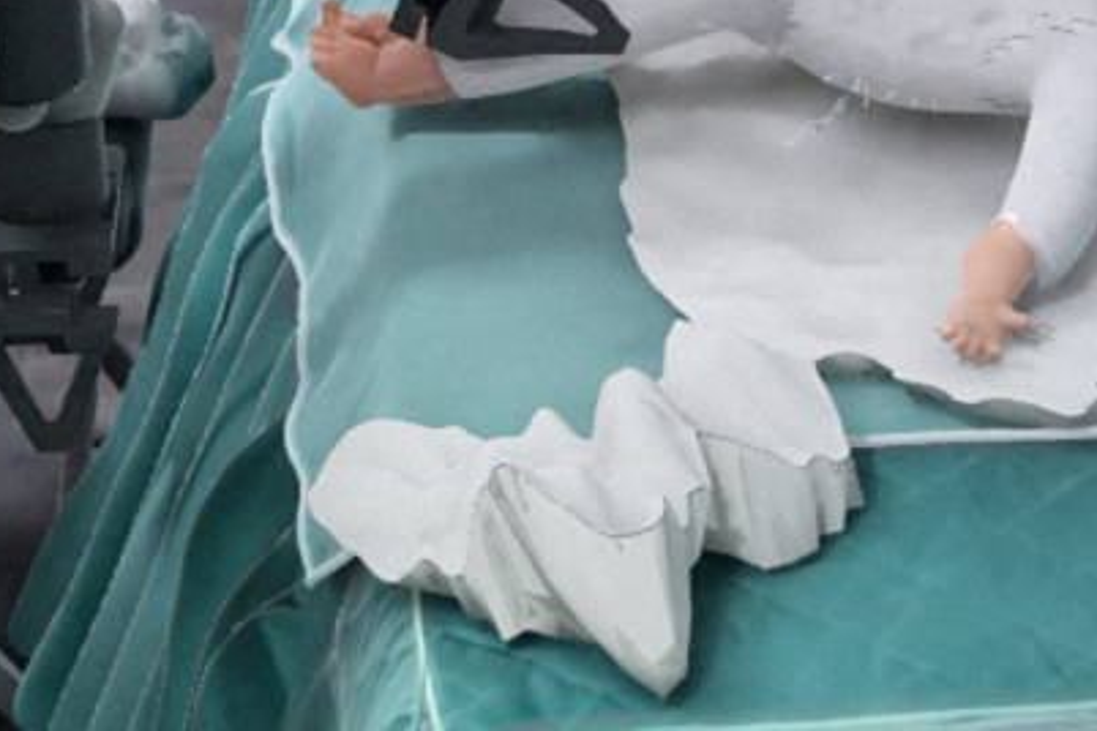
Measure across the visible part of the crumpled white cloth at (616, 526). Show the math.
True size ~ 18.9 cm
Endpoints: (425, 589), (849, 450)
Size in the image = sqrt((849 - 425)**2 + (589 - 450)**2) = 446 px
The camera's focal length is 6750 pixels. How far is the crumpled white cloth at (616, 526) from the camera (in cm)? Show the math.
Depth = focal length * true size / size in the image = 6750 * 18.9 / 446 = 286.0 cm
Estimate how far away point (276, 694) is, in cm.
297.6
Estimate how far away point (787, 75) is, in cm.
313.9
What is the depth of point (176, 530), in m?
3.345
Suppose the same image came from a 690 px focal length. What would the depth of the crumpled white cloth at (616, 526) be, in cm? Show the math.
Depth = focal length * true size / size in the image = 690 * 18.9 / 446 = 29.2 cm
